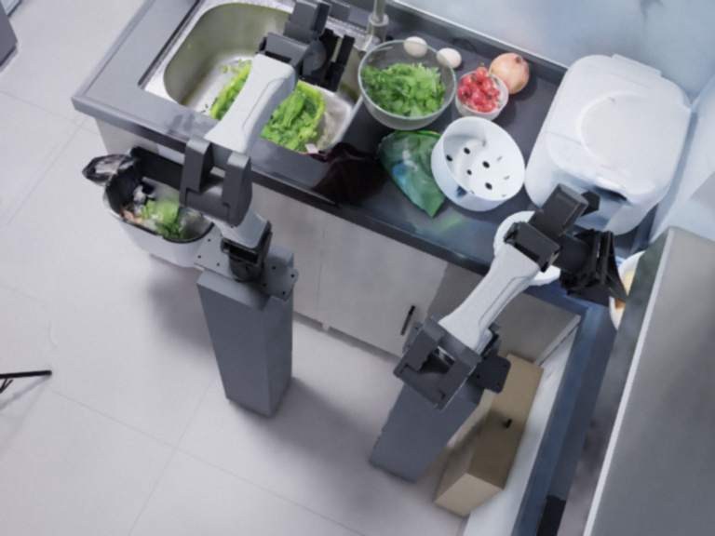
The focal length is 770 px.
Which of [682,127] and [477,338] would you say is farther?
[682,127]

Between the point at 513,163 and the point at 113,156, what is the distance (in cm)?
87.3

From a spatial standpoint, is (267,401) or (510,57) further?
(267,401)

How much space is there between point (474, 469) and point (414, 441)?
151 millimetres

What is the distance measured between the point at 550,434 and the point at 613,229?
0.43 m

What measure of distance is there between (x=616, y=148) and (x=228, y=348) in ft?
3.08

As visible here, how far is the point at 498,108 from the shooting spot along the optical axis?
1.65 m

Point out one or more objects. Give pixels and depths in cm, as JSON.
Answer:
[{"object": "clear glass bowl", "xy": [382, 59], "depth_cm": 166.1}, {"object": "white round container", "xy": [512, 174], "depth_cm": 161.4}]

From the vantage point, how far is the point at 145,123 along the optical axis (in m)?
1.61

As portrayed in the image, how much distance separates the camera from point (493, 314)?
109.0cm

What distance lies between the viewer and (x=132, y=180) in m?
1.77

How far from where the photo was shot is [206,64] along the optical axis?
1913mm

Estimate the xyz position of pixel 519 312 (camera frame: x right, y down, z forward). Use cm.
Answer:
(35.4, 9.6, 167.5)

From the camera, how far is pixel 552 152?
1.44 m

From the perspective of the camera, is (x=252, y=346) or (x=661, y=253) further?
(x=252, y=346)

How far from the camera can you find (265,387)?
1919mm

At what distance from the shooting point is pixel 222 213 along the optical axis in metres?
1.12

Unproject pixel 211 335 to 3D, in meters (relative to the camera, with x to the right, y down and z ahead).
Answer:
(-0.327, 0.151, 1.727)
